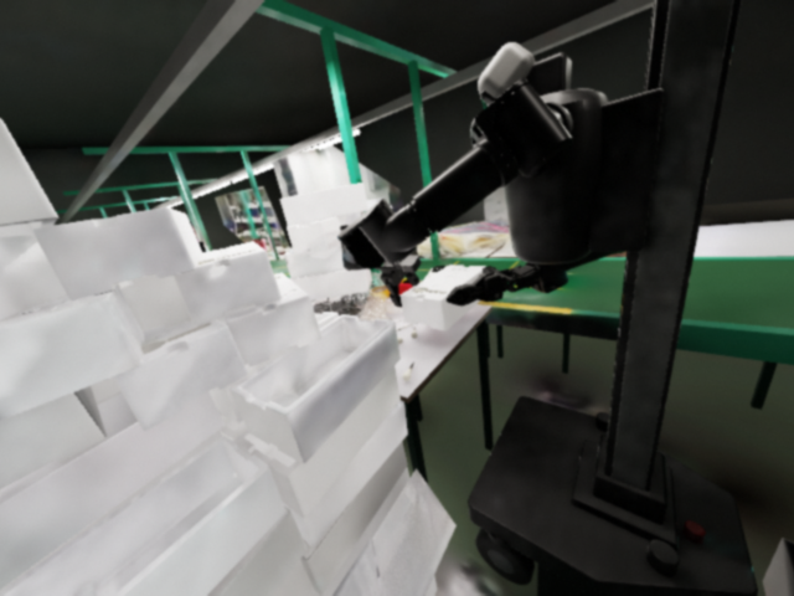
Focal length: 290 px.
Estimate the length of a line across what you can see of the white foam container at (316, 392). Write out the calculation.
Physical span ≈ 34.9 cm
Opposite edges: (253, 435), (397, 339)
Span in the image = √((397 − 253)² + (435 − 339)²) = 173 px
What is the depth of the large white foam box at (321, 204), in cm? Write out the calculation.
Physical span ≈ 32.5 cm
Opposite edges: (284, 212), (365, 196)
Span in the image = √((365 − 284)² + (212 − 196)²) = 83 px
Distance from the camera = focal length × physical span ÷ span in the image = 290 × 32.5 ÷ 83 = 113.6 cm
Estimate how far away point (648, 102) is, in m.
0.49
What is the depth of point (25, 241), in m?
0.46
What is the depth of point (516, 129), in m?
0.47
